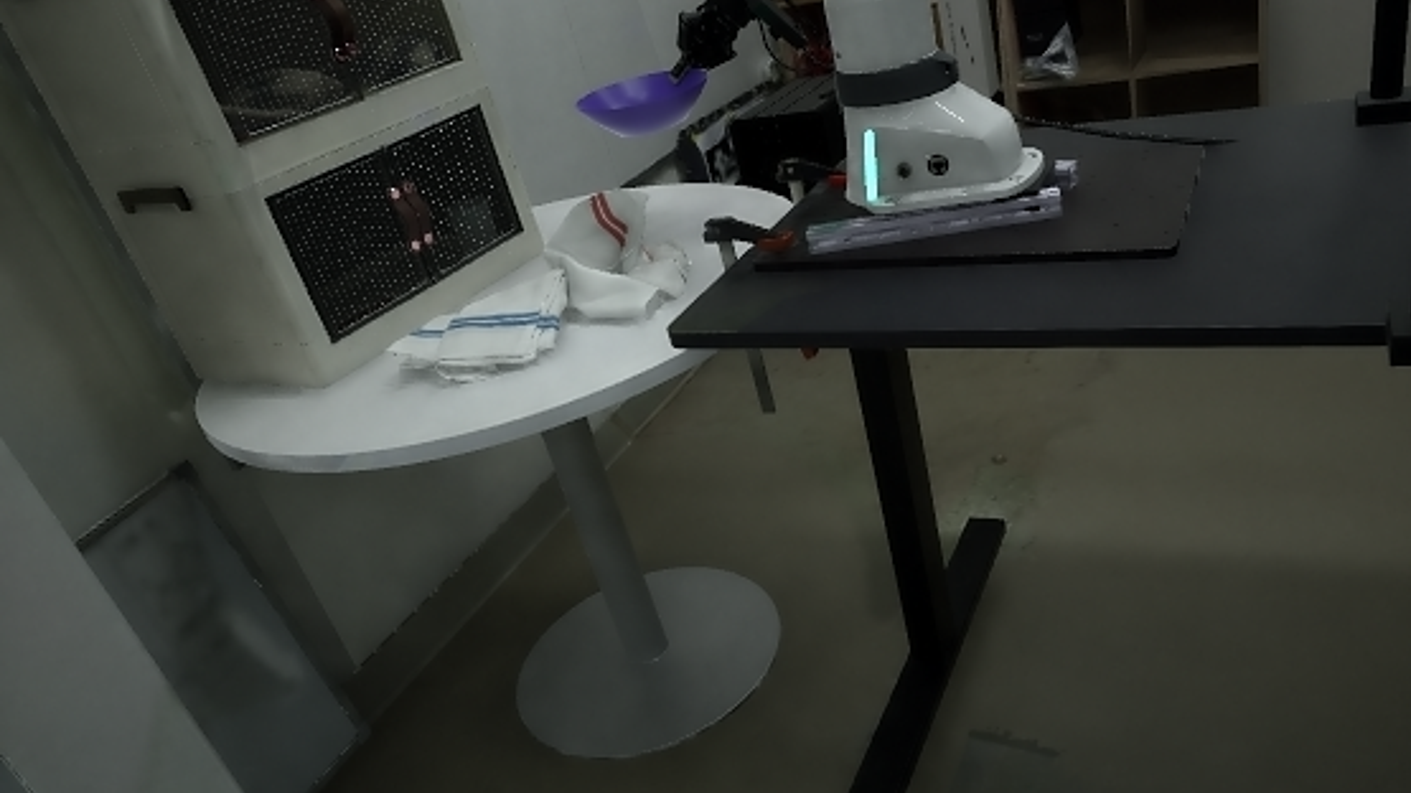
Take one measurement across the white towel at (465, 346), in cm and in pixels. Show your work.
Actual size ~ 20.9 cm
Edges: (412, 368), (566, 306)
Apparent size = sqrt((566 - 412)**2 + (368 - 306)**2) = 166 px
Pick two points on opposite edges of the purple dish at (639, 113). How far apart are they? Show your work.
Actual size ~ 16.8 cm
Edges: (587, 119), (701, 90)
Apparent size = sqrt((701 - 587)**2 + (119 - 90)**2) = 118 px
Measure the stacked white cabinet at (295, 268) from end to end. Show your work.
Actual size ~ 53.7 cm
Edges: (159, 307), (529, 203)
Apparent size = sqrt((529 - 159)**2 + (307 - 203)**2) = 384 px
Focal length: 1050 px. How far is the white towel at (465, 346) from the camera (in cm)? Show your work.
Depth = focal length * actual size / apparent size = 1050 * 20.9 / 166 = 132.2 cm
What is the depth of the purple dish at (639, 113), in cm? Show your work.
Depth = focal length * actual size / apparent size = 1050 * 16.8 / 118 = 149.5 cm
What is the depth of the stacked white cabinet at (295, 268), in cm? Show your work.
Depth = focal length * actual size / apparent size = 1050 * 53.7 / 384 = 146.8 cm
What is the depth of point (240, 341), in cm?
141.5
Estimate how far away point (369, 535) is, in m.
1.934
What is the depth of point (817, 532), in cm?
217.6
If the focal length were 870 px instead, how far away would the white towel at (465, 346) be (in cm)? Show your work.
Depth = focal length * actual size / apparent size = 870 * 20.9 / 166 = 109.5 cm
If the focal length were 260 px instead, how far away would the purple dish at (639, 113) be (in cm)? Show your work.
Depth = focal length * actual size / apparent size = 260 * 16.8 / 118 = 37.0 cm
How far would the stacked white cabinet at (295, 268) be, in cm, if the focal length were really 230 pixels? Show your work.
Depth = focal length * actual size / apparent size = 230 * 53.7 / 384 = 32.2 cm
